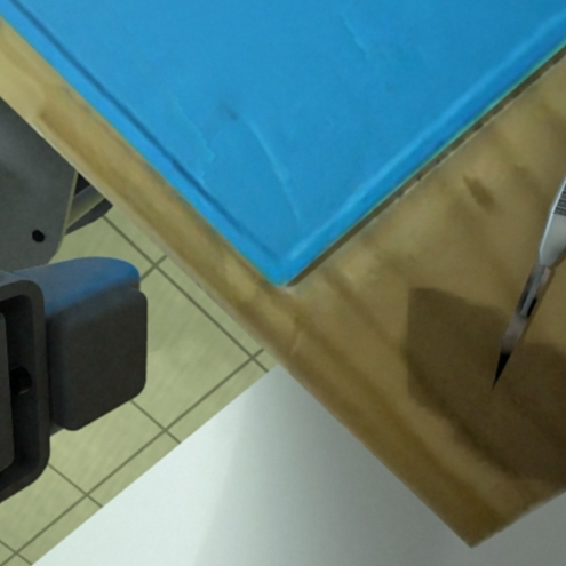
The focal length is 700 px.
Operator: If I'm looking through this camera, how far away is point (158, 73) (inches)? Number only.
Robot: 7.3
Operator: Find the distance between point (31, 15) and point (158, 73). (Unit: inches) Number only.
Robot: 1.3
Operator: What is the true 3D distance from point (560, 216) to point (305, 212) (inches)? Number only.
Robot: 2.7
Operator: For the log: distance between point (154, 37) and point (533, 33) (inches)? Number only.
Robot: 3.7
Operator: For this image, determine the depth of point (560, 216). (Unit: inches) Number only.
Robot: 7.4
Operator: I want to know how far point (154, 37) is from the camera. (Unit: inches) Number only.
Robot: 7.1
Operator: Range to point (533, 33) (inches)? Number only.
Robot: 6.8
Operator: distance camera point (31, 15)
(Unit: inches) Number only.
Robot: 7.2
